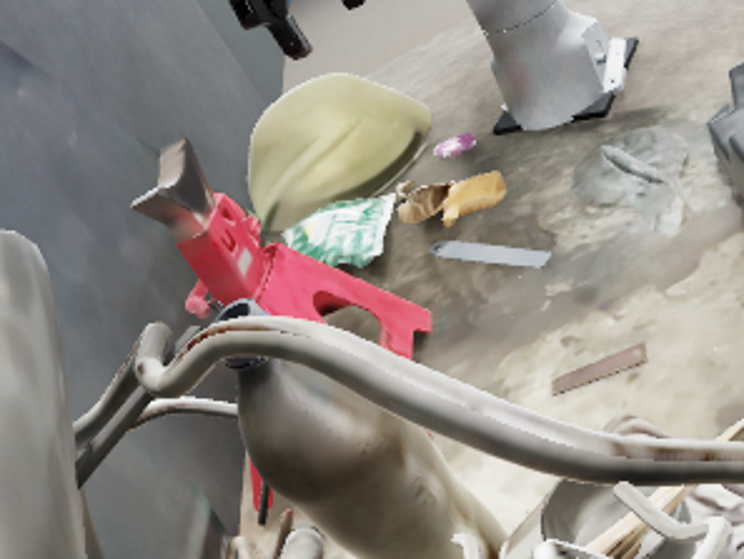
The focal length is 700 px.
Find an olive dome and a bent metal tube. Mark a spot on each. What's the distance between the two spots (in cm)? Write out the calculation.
Olive dome: pixel (299, 146), depth: about 101.0 cm
Bent metal tube: pixel (482, 409), depth: about 18.9 cm
Gap across the image: about 20.6 cm
Depth gap = 101.0 - 18.9 = 82.1 cm
Total distance = sqrt(gap across the image^2 + depth gap^2) = sqrt(20.6^2 + 82.1^2) = 84.6 cm
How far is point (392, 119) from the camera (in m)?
1.035
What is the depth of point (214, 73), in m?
1.251
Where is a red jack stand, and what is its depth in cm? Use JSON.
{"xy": [204, 214], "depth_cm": 53.2}
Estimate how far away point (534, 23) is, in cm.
81.7
